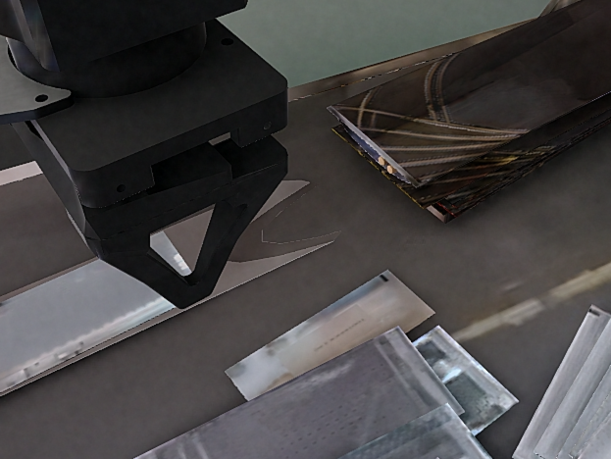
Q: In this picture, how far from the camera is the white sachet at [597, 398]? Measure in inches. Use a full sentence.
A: The white sachet at [597, 398] is at a depth of 10.4in.
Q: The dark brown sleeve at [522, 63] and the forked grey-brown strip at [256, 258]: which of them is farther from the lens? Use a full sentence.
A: Of the dark brown sleeve at [522, 63] and the forked grey-brown strip at [256, 258], the one farther from the camera is the dark brown sleeve.
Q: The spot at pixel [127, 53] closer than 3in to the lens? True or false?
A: false
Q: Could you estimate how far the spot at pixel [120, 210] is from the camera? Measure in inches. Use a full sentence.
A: The camera depth at the spot at pixel [120, 210] is 7.2in.
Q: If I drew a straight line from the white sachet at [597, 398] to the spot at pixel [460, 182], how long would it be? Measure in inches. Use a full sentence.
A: The distance from the white sachet at [597, 398] to the spot at pixel [460, 182] is 4.9in.
